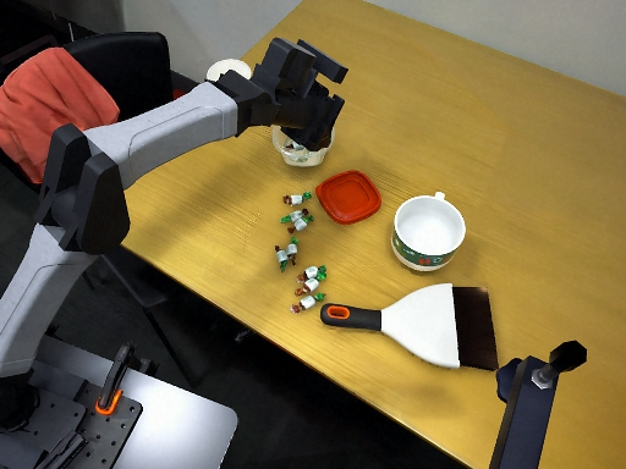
What depth does the camera see the red plastic lid near [352, 200] at? -> Its depth is about 37.3 in.
i need the depth for the wrapped candy near [305, 303] -> It's 32.4 in away.
Roughly how far is the wrapped candy near [305, 303] from the red plastic lid near [352, 200] in the actual scene? -> Close to 9.4 in.
Which is closer to the camera if you compare the spot at [202, 213] and the spot at [70, 186]? -> That would be the spot at [70, 186].
